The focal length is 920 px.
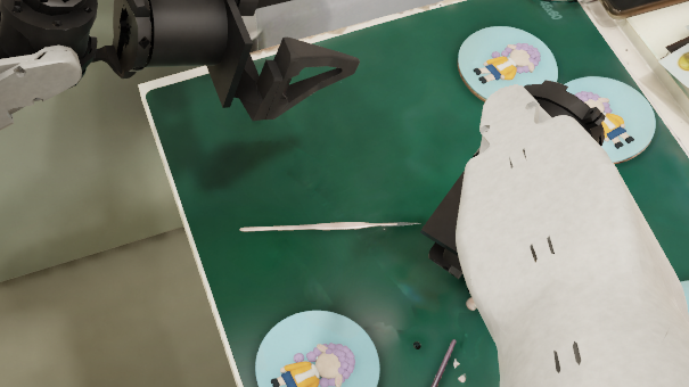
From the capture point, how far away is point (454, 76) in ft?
2.91

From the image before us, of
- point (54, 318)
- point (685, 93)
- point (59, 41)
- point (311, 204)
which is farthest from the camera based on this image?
point (54, 318)

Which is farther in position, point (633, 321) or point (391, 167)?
point (391, 167)

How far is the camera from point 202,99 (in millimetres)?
862

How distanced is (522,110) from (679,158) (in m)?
0.37

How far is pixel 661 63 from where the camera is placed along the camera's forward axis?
85.0 centimetres

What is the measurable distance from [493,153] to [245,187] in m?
0.34

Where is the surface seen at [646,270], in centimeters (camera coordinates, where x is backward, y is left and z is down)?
(-41.7, -13.7, 3.5)

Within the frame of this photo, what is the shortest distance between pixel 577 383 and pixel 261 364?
39.5cm

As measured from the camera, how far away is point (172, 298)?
1543 millimetres

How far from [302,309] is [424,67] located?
281mm

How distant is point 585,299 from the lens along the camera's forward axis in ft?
1.31

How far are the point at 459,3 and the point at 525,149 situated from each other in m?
0.46

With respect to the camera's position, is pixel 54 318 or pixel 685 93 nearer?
pixel 685 93

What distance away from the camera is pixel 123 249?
1.59 metres

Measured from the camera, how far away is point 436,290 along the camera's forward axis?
765 millimetres

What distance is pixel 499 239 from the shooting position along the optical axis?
45.9 cm

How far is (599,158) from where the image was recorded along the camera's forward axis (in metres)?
0.46

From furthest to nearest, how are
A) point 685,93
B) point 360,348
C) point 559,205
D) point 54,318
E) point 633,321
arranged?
point 54,318 > point 685,93 > point 360,348 > point 559,205 > point 633,321

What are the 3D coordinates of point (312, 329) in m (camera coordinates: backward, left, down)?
(-0.736, 0.026, 0.109)

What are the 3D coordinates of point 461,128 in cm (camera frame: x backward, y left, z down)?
(-85.5, -10.9, -6.1)

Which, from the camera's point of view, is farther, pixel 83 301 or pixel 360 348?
pixel 83 301

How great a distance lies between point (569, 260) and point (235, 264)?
0.40 meters
